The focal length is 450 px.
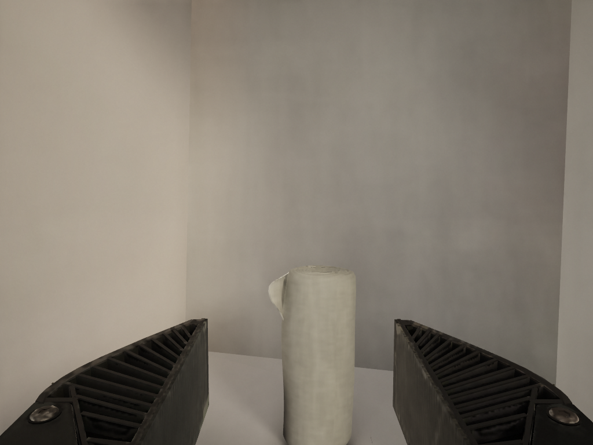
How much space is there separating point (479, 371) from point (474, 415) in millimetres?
19

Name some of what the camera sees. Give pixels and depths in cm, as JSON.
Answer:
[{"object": "small white cylinder", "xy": [317, 307], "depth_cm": 21.0}]

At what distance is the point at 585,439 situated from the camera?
0.07m

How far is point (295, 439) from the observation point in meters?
0.21

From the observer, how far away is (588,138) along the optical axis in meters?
0.26

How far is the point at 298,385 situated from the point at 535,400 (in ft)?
0.47

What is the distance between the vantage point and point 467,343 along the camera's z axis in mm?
108

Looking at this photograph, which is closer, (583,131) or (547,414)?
(547,414)

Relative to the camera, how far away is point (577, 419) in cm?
7.8

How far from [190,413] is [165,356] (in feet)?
0.05

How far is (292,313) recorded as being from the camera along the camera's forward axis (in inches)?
8.45

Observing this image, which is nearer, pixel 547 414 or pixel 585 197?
pixel 547 414

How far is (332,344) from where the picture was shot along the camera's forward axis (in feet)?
0.69

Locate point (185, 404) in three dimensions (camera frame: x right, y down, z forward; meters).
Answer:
(-0.025, 0.041, 0.101)

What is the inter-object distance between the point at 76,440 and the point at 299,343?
0.14 m

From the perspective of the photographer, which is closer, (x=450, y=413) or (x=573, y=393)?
(x=450, y=413)

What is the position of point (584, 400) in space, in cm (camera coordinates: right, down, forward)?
(16.4, 10.1, 25.6)

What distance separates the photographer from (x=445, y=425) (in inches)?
3.26
